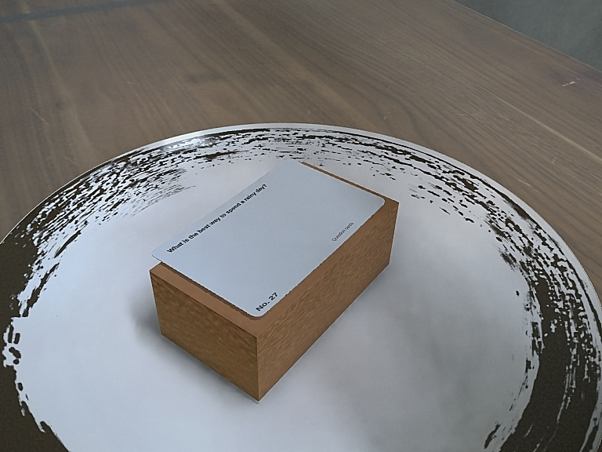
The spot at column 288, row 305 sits 207 millimetres from the camera.
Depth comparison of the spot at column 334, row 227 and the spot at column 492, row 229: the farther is the spot at column 492, row 229.
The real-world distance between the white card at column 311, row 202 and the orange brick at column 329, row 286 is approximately 41 millimetres.
